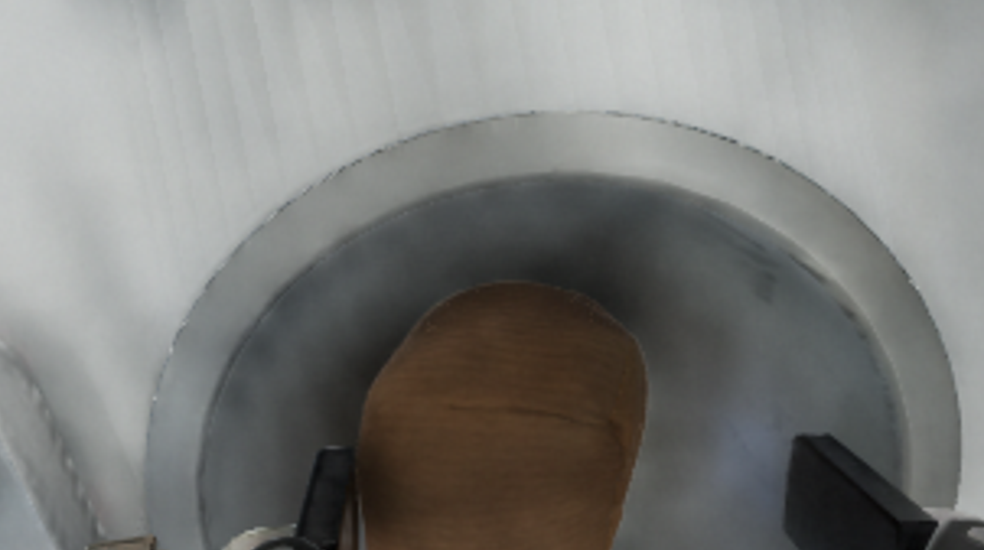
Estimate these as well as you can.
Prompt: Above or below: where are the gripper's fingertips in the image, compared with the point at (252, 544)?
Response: Above.

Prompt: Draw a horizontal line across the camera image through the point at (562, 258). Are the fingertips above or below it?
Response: Below.

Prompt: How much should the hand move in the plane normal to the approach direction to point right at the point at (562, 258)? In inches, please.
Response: 0.2 in right and 1.4 in up.

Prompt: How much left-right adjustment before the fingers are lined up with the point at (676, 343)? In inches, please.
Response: 1.4 in right.

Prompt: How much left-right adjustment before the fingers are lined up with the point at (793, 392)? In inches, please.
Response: 2.2 in right.

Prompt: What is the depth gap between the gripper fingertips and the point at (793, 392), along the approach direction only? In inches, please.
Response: 0.6 in.

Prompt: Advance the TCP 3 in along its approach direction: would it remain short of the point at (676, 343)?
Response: No.

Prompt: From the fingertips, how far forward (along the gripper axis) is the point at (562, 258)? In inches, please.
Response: 1.5 in.

